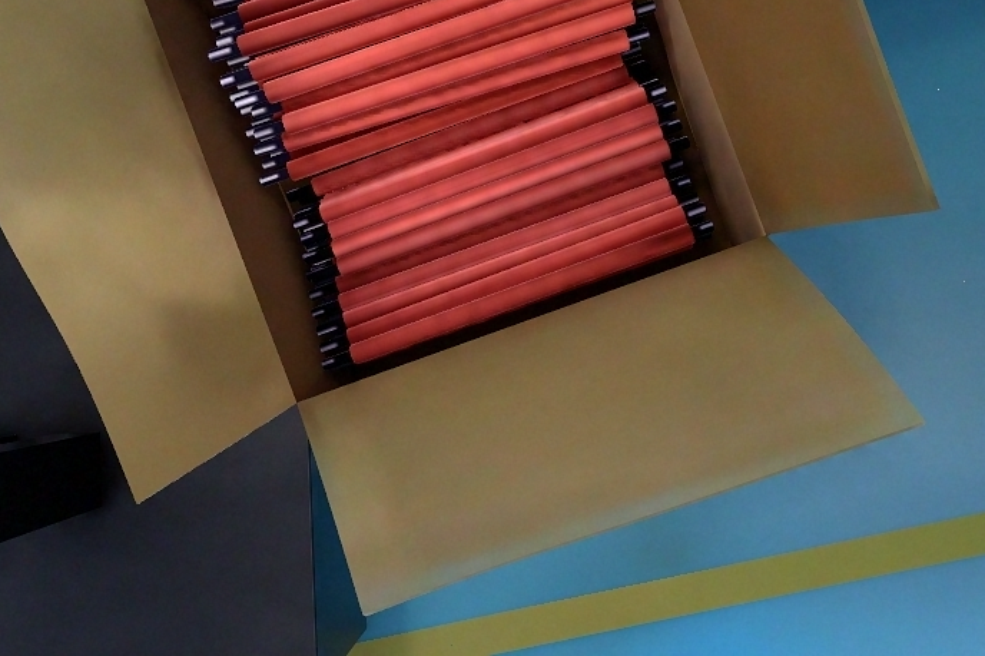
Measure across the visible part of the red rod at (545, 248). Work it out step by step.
Physical span: about 26.7 cm
Endpoints: (316, 331), (697, 194)
Apparent span = sqrt((697 - 316)^2 + (331 - 194)^2) = 405 px
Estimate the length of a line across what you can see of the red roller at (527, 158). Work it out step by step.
Physical span: about 26.7 cm
Endpoints: (302, 242), (675, 104)
Apparent span = sqrt((675 - 302)^2 + (242 - 104)^2) = 398 px
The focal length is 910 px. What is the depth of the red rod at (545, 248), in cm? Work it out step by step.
Depth = focal length * physical span / apparent span = 910 * 26.7 / 405 = 60.0 cm
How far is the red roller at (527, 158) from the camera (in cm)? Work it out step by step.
Depth = focal length * physical span / apparent span = 910 * 26.7 / 398 = 61.0 cm
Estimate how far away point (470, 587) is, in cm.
120.3
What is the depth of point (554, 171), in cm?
60.3
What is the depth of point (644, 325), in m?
0.49
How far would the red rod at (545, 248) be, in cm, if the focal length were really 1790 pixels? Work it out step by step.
Depth = focal length * physical span / apparent span = 1790 * 26.7 / 405 = 118.0 cm
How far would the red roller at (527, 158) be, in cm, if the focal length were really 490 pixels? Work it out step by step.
Depth = focal length * physical span / apparent span = 490 * 26.7 / 398 = 32.9 cm
